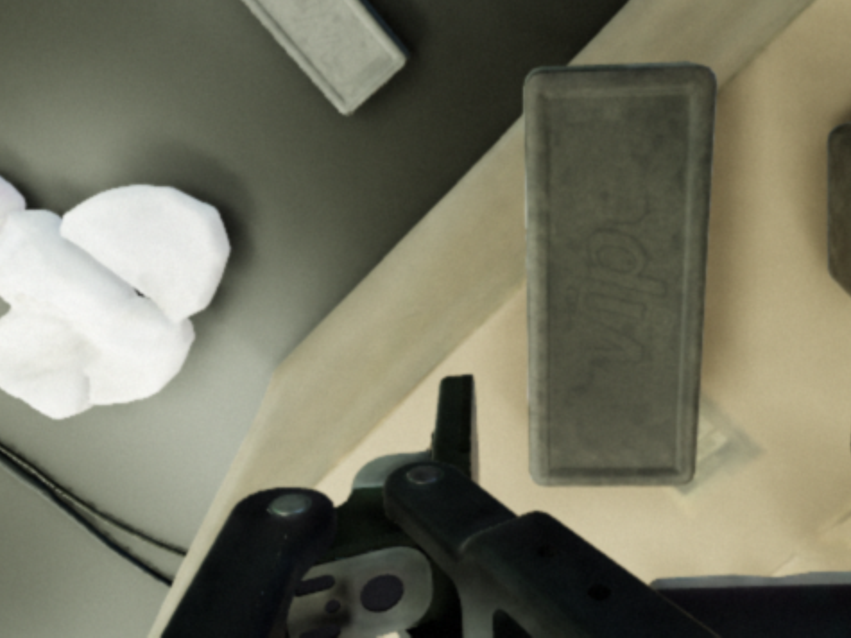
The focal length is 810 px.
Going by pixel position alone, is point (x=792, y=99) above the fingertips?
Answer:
yes
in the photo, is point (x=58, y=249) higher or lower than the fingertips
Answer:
higher
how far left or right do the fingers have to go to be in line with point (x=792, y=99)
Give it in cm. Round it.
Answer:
5 centimetres right
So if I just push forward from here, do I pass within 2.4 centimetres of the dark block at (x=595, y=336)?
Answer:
yes
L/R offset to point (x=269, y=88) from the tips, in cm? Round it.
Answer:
17 centimetres left
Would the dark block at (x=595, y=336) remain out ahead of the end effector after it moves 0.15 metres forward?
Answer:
no
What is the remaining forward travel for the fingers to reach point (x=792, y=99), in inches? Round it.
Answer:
3 inches
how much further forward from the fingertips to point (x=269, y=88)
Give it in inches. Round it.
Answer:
14 inches
